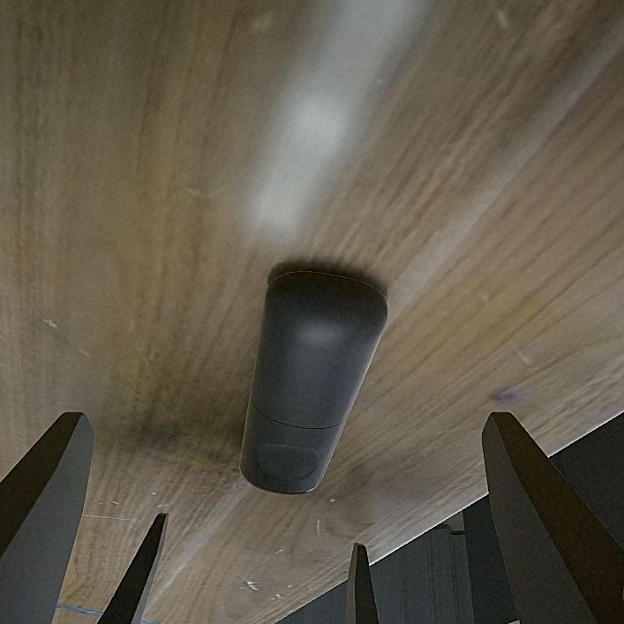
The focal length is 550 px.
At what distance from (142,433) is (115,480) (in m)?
0.062

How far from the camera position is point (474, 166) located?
0.488 ft

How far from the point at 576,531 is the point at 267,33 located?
0.121 m

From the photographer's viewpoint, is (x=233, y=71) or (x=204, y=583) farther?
(x=204, y=583)

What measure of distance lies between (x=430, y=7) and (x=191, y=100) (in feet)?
0.205

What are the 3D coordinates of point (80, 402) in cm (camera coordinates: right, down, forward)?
(-10.8, 4.3, 25.5)

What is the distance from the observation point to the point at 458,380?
21.8 cm

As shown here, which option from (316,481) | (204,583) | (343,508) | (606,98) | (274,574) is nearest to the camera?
(606,98)

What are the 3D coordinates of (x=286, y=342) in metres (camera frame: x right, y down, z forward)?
(-0.008, 0.010, 0.180)

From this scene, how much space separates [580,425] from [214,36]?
20.6cm

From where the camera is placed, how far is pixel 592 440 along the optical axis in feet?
1.578

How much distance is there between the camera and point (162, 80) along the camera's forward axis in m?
0.138

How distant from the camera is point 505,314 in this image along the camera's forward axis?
189 mm

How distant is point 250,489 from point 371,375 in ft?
0.416

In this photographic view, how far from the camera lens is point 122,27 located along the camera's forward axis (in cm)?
13.0

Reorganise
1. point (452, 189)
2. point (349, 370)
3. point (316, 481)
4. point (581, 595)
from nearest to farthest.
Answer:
point (581, 595), point (452, 189), point (349, 370), point (316, 481)

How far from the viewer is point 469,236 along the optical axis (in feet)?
0.544

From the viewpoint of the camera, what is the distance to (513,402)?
22.5 cm

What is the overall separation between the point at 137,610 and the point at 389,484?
0.132 meters

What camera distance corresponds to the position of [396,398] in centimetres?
23.1

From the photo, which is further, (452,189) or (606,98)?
(452,189)

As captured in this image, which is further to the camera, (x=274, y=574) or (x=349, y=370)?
(x=274, y=574)

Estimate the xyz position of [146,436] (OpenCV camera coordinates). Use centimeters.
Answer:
(-8.3, 6.2, 27.3)
